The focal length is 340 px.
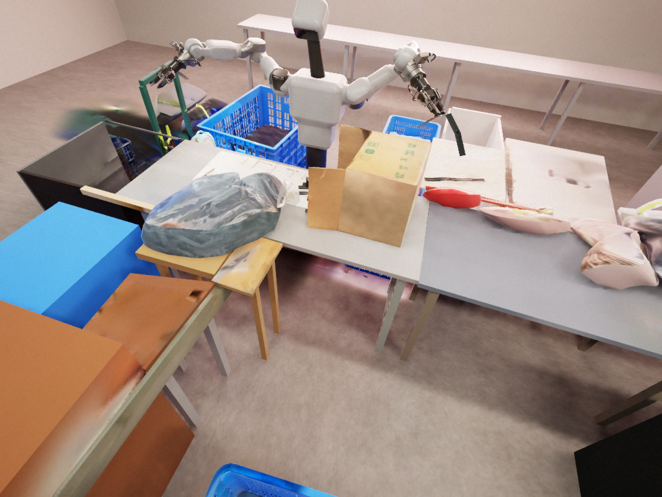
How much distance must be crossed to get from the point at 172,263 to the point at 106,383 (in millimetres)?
541

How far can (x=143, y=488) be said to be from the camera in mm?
1290

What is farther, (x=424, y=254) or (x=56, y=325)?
(x=424, y=254)

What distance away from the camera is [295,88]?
5.688 feet

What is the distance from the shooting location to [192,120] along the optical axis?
2.636 meters

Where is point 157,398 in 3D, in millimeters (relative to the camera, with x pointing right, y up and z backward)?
(-626, -542, -1218)

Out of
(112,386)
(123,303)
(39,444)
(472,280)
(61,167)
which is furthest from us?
(61,167)

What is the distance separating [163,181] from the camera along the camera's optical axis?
1753mm

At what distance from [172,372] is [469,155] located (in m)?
1.995

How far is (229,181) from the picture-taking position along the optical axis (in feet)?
5.103

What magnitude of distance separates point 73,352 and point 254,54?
1.763 metres

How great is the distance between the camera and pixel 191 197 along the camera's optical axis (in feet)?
4.901

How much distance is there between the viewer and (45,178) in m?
1.724

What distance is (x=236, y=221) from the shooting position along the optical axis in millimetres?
1394

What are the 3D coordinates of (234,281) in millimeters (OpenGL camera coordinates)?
(-383, -129, -1336)

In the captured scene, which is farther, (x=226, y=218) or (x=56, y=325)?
(x=226, y=218)

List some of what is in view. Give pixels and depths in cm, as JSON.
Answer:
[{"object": "blue plastic crate", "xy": [265, 119], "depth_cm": 324.3}, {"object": "brown cardboard box", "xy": [385, 195], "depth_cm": 138.4}, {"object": "small wooden table", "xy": [242, 269], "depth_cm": 137.9}, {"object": "translucent plastic bag", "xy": [224, 207], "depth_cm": 143.9}]

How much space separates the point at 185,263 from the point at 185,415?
718 millimetres
